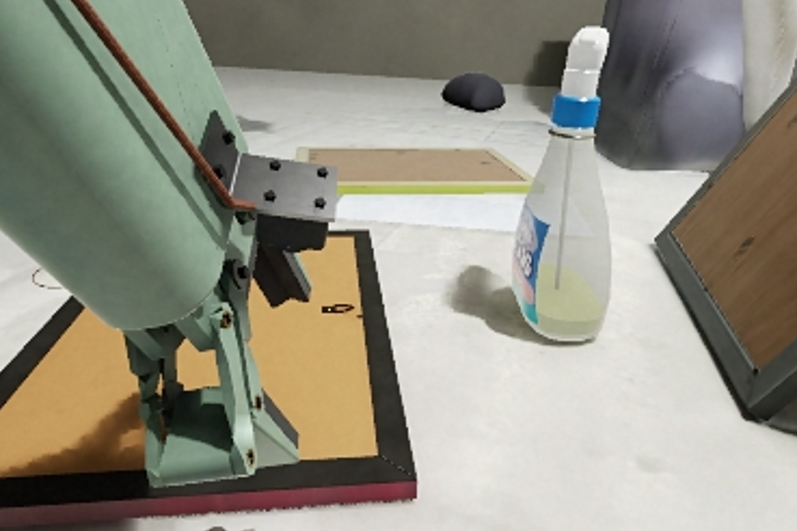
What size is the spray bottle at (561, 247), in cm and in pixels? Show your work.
Physical span ≈ 15.6 cm
Edge pixels: (561, 127), (561, 341)
Span in the image = 341 - 127 = 214 px
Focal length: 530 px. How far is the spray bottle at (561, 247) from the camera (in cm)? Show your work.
Distance = focal length * physical span / span in the image = 530 * 15.6 / 214 = 38.6 cm
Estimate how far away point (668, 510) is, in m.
0.270
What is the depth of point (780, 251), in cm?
38.8
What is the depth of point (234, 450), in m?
0.166
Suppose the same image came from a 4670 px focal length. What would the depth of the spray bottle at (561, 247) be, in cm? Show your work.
Distance = focal length * physical span / span in the image = 4670 * 15.6 / 214 = 340.4 cm
